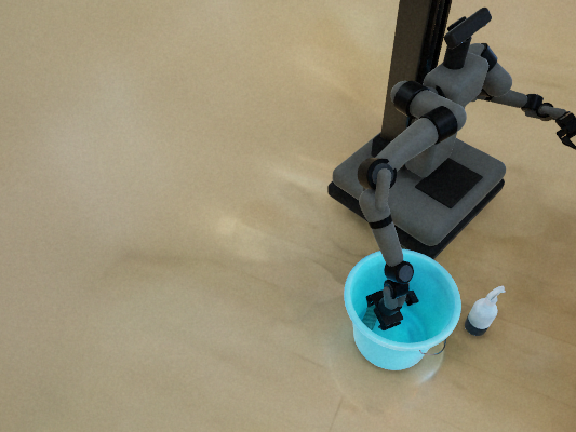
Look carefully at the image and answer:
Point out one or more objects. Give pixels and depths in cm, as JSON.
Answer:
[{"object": "white spray bottle", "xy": [481, 324], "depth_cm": 151.0}]

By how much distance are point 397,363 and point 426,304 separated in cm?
22.1

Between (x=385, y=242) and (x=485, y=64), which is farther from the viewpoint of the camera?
(x=485, y=64)

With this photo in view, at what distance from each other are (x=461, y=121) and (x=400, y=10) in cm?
37.7

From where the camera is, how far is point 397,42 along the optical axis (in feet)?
4.790

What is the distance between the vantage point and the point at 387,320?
4.724 ft

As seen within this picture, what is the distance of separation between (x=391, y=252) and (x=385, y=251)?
0.017m

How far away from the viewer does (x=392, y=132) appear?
1709 millimetres

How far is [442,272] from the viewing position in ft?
4.650

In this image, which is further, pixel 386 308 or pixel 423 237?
pixel 423 237

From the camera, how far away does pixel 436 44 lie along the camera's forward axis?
4.788 feet

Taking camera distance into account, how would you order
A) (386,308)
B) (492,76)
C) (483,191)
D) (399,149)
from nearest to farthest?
(399,149) → (386,308) → (492,76) → (483,191)

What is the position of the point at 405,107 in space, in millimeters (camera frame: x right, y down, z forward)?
(340, -313, 1388)

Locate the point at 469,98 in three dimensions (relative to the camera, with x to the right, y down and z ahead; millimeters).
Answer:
(549, -354, 1464)

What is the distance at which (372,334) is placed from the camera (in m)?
1.307

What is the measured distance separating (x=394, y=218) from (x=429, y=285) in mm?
288

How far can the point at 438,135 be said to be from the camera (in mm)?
1289

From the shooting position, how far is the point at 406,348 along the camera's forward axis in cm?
128.0
